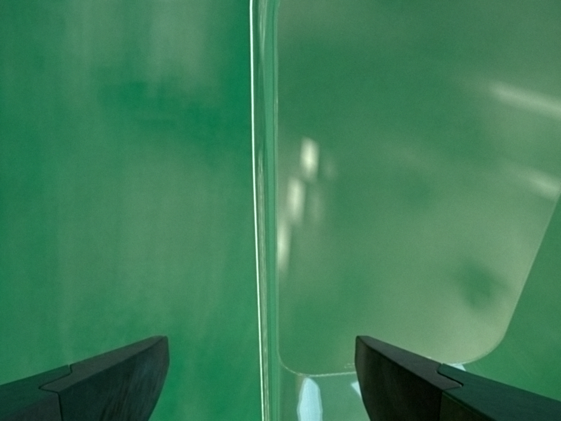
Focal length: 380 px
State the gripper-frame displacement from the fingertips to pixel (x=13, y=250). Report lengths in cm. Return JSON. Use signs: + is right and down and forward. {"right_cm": -12.3, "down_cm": -0.8, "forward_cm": 6.7}
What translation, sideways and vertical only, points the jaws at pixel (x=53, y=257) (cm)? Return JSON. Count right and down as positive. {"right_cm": -10.6, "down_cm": -0.4}
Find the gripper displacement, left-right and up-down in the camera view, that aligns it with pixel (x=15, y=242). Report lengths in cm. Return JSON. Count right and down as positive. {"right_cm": -12.1, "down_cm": -1.3}
